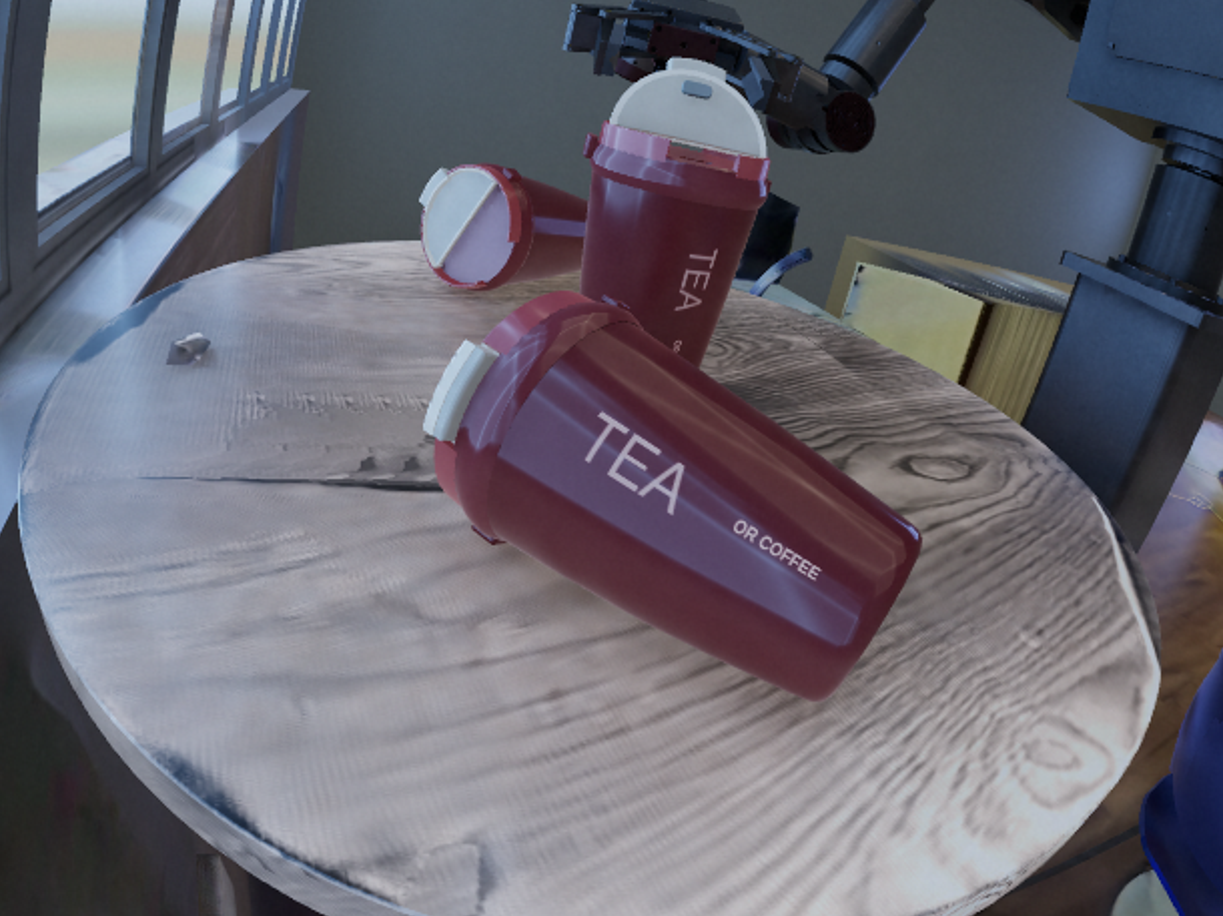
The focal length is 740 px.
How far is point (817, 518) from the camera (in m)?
0.190
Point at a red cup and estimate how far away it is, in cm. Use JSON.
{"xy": [762, 544], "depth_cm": 18.6}
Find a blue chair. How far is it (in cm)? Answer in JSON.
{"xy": [1211, 838], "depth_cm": 69.4}
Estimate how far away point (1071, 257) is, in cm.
63.4
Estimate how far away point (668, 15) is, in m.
0.458
